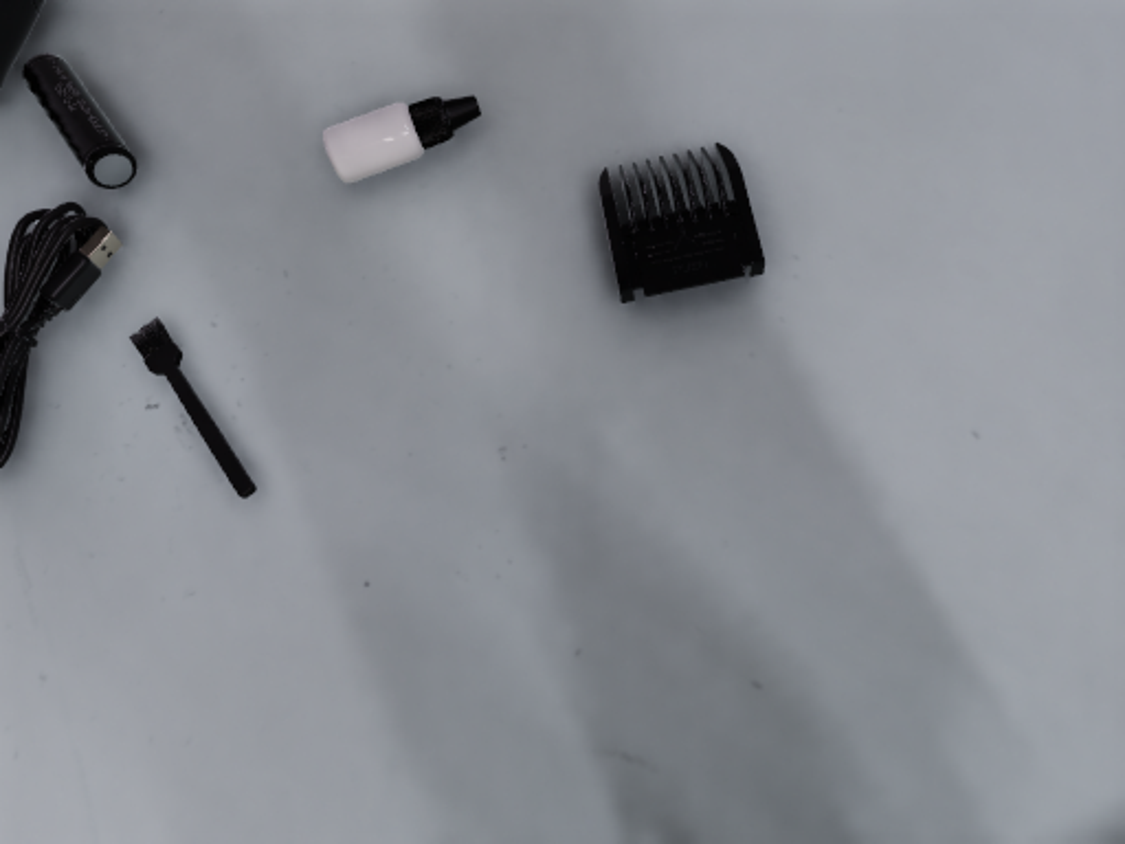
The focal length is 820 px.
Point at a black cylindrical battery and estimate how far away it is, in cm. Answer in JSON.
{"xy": [56, 82], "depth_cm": 32.1}
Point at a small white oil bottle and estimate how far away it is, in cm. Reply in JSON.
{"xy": [350, 146], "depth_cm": 28.7}
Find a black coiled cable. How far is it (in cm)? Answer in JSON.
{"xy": [62, 286], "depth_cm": 28.6}
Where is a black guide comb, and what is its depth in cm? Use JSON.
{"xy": [649, 262], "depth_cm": 26.1}
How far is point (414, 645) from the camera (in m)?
0.240
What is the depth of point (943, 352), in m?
0.248
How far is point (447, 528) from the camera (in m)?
0.252
